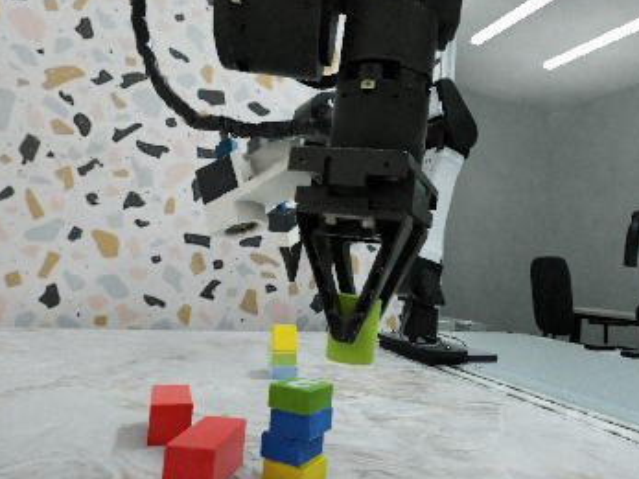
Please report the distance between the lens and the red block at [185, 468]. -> Relative to the camera, the red block at [185, 468] sits at a depth of 26.7 cm.
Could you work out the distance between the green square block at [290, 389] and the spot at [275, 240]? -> A straight line from the green square block at [290, 389] to the spot at [275, 240] would be 37.2 cm long.
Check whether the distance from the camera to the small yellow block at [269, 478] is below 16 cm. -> nope
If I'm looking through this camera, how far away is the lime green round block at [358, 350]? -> Measured from the camera, the lime green round block at [358, 350] is 26.8 cm away.
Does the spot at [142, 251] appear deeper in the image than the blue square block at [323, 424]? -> yep
